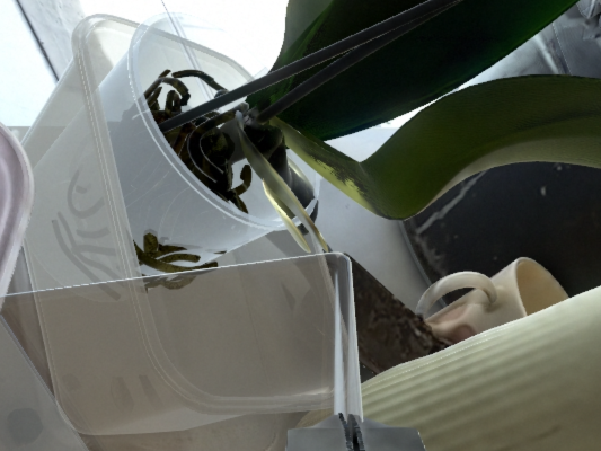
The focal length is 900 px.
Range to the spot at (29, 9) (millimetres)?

1808 millimetres

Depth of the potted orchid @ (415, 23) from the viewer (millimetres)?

345 millimetres

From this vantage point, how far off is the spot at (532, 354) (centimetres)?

41.7 centimetres

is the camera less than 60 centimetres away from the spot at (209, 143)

Yes

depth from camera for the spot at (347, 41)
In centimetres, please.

35.6 centimetres

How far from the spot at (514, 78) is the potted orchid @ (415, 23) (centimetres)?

6.3 centimetres

